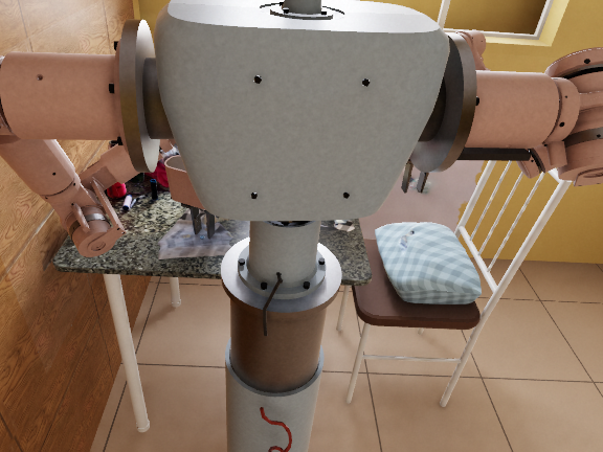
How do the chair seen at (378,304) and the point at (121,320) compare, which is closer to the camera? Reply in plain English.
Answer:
The point at (121,320) is nearer the lens.
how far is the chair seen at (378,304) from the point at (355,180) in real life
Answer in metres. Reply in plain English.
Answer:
The distance is about 0.96 m.
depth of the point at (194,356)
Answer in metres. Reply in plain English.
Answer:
Depth: 1.74 m.
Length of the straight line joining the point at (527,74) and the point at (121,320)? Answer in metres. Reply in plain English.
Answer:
1.06 m
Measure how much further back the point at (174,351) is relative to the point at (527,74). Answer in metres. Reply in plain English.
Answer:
About 1.20 m further away.
